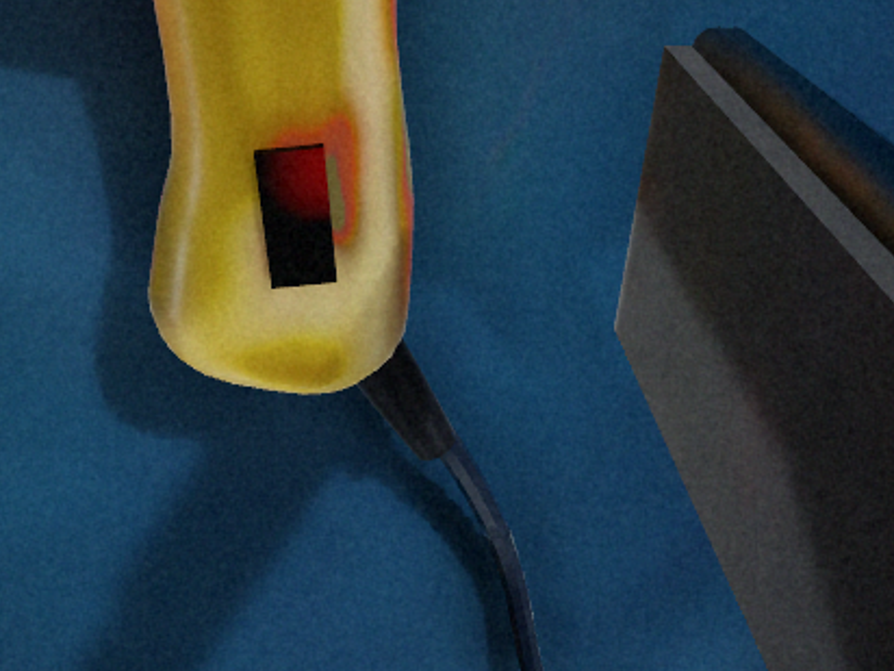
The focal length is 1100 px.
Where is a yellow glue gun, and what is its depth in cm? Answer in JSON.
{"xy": [270, 194], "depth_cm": 11.1}
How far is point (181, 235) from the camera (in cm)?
11.6
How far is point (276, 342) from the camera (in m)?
0.121
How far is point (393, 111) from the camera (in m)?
0.111
